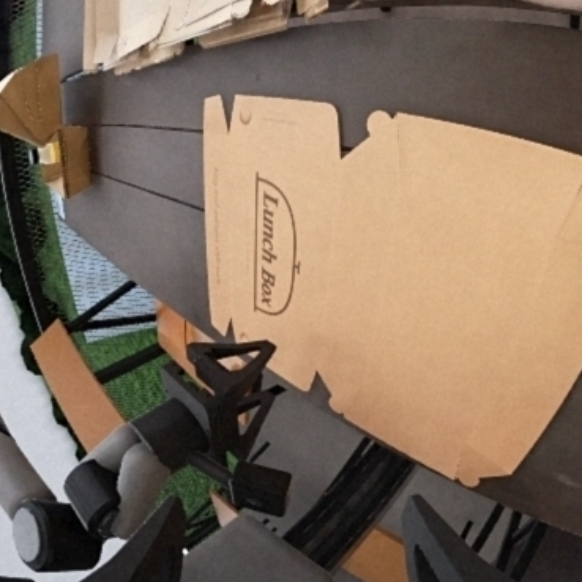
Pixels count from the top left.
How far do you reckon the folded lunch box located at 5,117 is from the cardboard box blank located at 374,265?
56.2 cm.
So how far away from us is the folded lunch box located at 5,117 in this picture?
41.3 cm.
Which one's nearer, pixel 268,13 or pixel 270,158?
Pixel 268,13.
